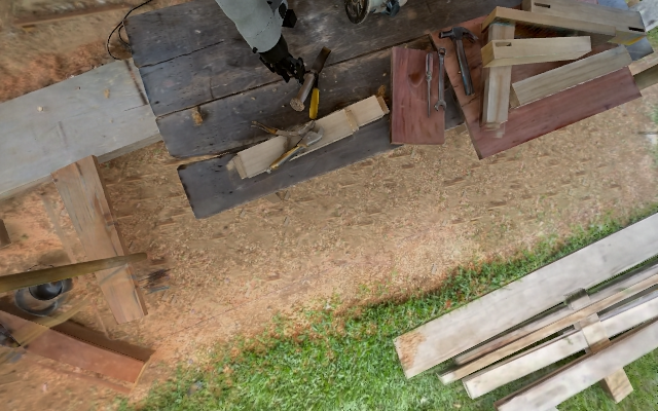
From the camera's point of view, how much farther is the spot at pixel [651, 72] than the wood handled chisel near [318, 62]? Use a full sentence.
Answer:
With the wood handled chisel near [318, 62] set to zero depth, the spot at pixel [651, 72] sits at 288 millimeters.
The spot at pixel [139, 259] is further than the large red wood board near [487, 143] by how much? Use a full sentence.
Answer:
The spot at pixel [139, 259] is farther from the camera than the large red wood board near [487, 143] by 540 millimeters.
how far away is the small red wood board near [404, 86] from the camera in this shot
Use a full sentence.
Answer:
Relative to the camera, the small red wood board near [404, 86] sits at a depth of 828 millimeters.
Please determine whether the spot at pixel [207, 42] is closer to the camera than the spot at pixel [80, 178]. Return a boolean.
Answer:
true
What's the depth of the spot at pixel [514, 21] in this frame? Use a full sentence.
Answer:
The range from the camera to the spot at pixel [514, 21] is 833 millimeters.
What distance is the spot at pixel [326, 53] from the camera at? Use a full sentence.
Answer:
The camera is separated from the spot at pixel [326, 53] by 825 millimeters.
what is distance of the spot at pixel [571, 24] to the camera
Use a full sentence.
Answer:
Looking through the camera, the spot at pixel [571, 24] is about 849 millimeters away.
